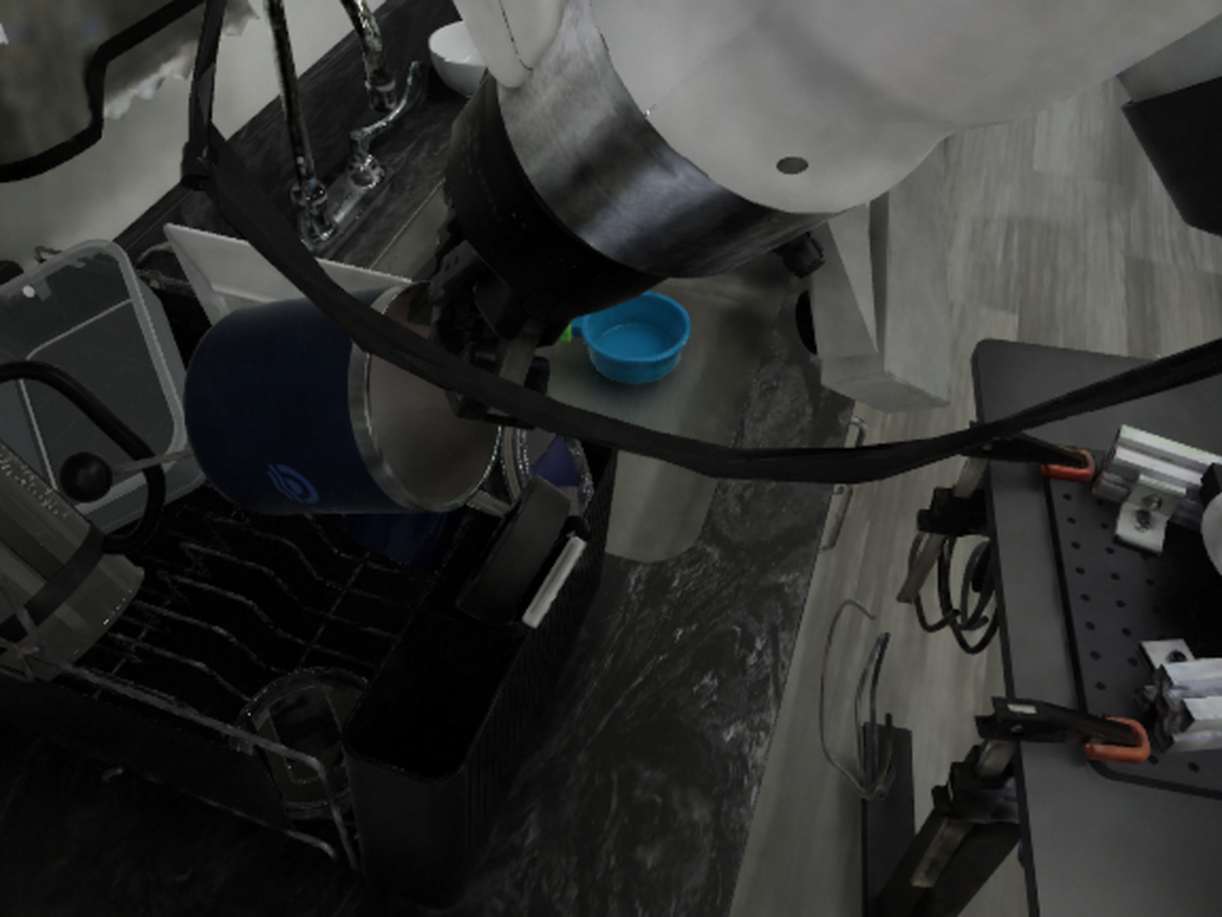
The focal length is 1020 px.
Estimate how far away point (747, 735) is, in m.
0.654
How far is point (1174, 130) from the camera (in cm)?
21.4
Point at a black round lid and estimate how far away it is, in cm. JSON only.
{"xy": [484, 593], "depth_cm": 49.8}
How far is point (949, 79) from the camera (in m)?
0.152
